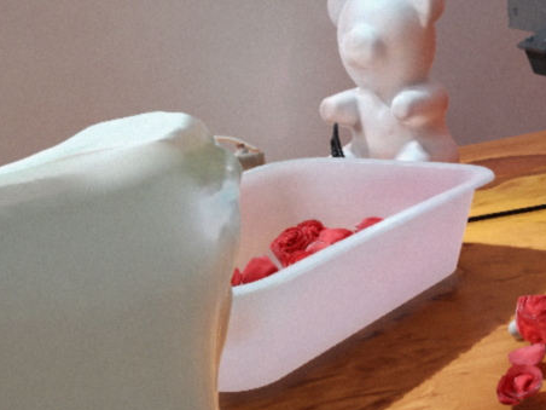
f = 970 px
(1) What distance separates the black power cord at pixel column 510, row 212 from pixel column 155, row 127?
(A) 238 mm
(B) 124 mm
(C) 884 mm
(D) 459 mm
Solution: (D) 459 mm
(2) Of the two, pixel column 155, row 127 and the white bear figurine at pixel column 401, row 57, which is closest to the camera?
(A) pixel column 155, row 127
(B) the white bear figurine at pixel column 401, row 57
Solution: (A) pixel column 155, row 127
(3) Which object has the greater depth, pixel column 424, row 234 or the black power cord at pixel column 510, row 212?
(A) pixel column 424, row 234
(B) the black power cord at pixel column 510, row 212
Solution: (B) the black power cord at pixel column 510, row 212
(4) So how far away from us is pixel column 105, row 205 in this picture?
(A) 346 mm
(B) 1630 mm
(C) 3536 mm
(D) 751 mm
Solution: (A) 346 mm
(5) Let me know the depth of pixel column 35, row 169.
(A) 784 mm
(B) 404 mm
Solution: (B) 404 mm
(6) how far is it the white bear figurine at pixel column 401, row 57 to pixel column 424, row 234
(A) 130 mm
(B) 205 mm
(C) 510 mm
(D) 323 mm
Solution: (D) 323 mm
(7) How far from the camera would you say pixel column 6, row 362 is?
(A) 337 mm
(B) 167 mm
(C) 237 mm
Solution: (A) 337 mm
(8) Pixel column 35, row 169 from pixel column 83, row 309, distance?
(A) 89 mm
(B) 57 mm
(C) 215 mm
(D) 138 mm
Solution: (A) 89 mm
